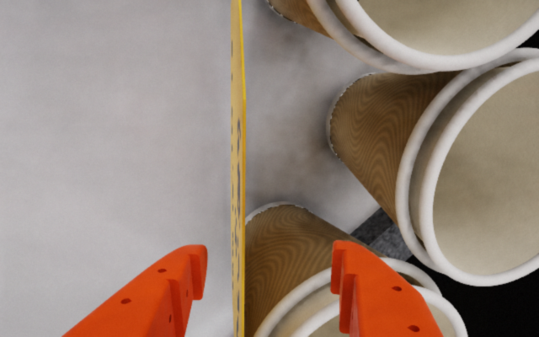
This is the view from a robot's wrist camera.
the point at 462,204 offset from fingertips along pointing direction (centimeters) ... 8
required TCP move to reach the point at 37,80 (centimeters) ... left by 10, up by 3, forward by 9
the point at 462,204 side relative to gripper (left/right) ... right
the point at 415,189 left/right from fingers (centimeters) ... right by 5
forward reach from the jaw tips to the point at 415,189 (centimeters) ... 4
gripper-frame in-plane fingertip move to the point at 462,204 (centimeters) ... right by 9, down by 3
